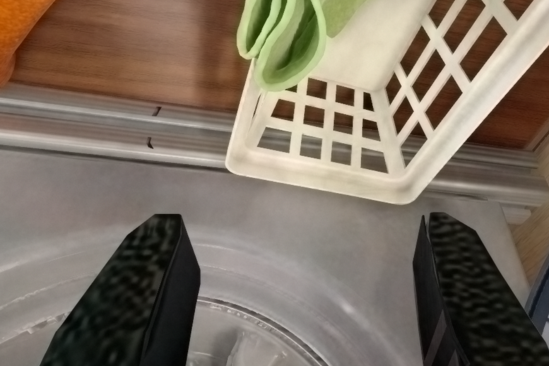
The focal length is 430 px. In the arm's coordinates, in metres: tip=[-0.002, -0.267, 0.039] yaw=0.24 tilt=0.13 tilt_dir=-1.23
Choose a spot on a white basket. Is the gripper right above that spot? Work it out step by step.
White basket: pixel (389, 14)
Where the gripper would land: (310, 21)
Offset right in the picture: about 0.038 m
Offset up in the picture: about -0.018 m
Picture right, in the arm's axes = (cos(yaw), sin(yaw)) = (cos(0.24), sin(0.24)) = (0.971, 0.238)
Picture up, in the arm's axes = (-sin(yaw), cos(yaw)) = (-0.238, 0.971)
Move = offset right * picture right + offset up * picture up = 0.038 * (0.971, 0.238) + (-0.018) * (-0.238, 0.971) = (0.041, -0.008) m
Target = tip + move = (-0.002, -0.267) + (0.041, -0.008) = (0.039, -0.275) m
Length of the move = sqrt(0.041^2 + (-0.008)^2) = 0.042 m
Lined up (within 0.02 m)? 0.042 >= 0.02, so no
